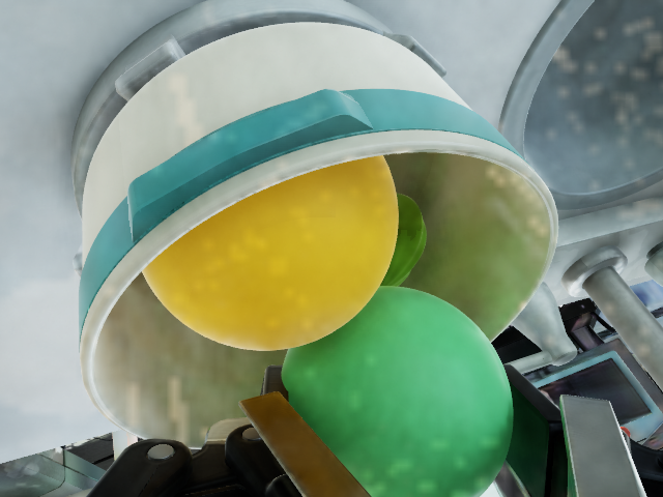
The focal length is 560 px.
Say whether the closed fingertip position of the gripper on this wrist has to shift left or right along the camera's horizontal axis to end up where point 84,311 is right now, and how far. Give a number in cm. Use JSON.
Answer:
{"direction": "left", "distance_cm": 6.8}

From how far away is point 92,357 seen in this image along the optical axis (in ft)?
0.38

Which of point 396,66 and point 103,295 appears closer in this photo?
point 103,295

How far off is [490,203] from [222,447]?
0.10m

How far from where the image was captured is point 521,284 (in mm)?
166

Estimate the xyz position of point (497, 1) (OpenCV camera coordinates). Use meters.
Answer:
(0.056, -0.083, 0.190)

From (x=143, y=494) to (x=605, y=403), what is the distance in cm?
9.3

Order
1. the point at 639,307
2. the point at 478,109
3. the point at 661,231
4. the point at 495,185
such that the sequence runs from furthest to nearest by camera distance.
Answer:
the point at 661,231 → the point at 639,307 → the point at 478,109 → the point at 495,185

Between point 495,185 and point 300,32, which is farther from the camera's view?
point 495,185

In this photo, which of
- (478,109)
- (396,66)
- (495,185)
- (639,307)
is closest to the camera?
(396,66)

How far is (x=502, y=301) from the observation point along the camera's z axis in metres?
0.17

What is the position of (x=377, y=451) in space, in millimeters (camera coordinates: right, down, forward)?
(10, 46, 125)

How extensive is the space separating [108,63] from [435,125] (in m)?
0.10

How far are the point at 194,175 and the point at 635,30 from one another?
0.29m

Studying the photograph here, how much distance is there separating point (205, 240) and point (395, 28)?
0.370ft

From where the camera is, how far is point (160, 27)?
155 mm

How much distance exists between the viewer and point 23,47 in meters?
0.15

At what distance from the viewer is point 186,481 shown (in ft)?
0.35

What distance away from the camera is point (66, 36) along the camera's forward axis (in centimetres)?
15.1

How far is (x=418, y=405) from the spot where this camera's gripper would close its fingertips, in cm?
4.5

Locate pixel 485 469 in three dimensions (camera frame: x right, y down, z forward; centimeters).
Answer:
(3.6, 5.2, 13.3)

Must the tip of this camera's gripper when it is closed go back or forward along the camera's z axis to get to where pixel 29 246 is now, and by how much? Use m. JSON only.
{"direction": "forward", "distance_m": 0.029}

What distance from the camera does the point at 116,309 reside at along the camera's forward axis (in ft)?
0.53

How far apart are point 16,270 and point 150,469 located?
136 mm

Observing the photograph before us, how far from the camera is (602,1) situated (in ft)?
0.94

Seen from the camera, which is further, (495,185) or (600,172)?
(600,172)

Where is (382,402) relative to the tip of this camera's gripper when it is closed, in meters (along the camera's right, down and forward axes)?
(-0.005, -0.008, -0.044)
